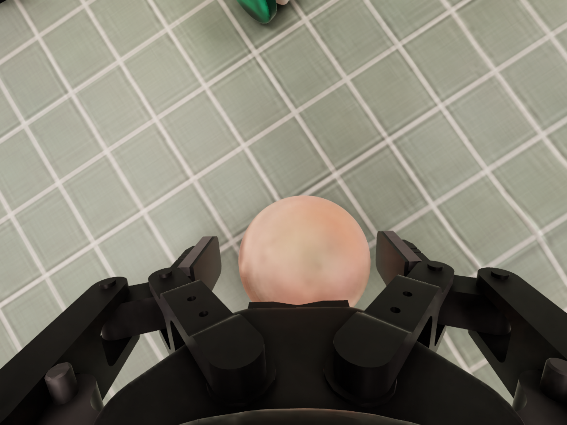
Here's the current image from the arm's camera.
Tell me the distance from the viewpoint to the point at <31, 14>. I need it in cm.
Somewhere near 19.1 cm.
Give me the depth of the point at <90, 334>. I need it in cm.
Somewhere near 7.9 cm.
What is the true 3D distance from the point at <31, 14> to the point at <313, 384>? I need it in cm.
approx 28.0 cm
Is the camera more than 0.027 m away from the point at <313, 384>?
Yes.
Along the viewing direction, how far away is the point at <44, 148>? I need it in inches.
Estimated at 7.3 in.
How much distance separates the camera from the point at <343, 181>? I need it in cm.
I'd say 17.4 cm.
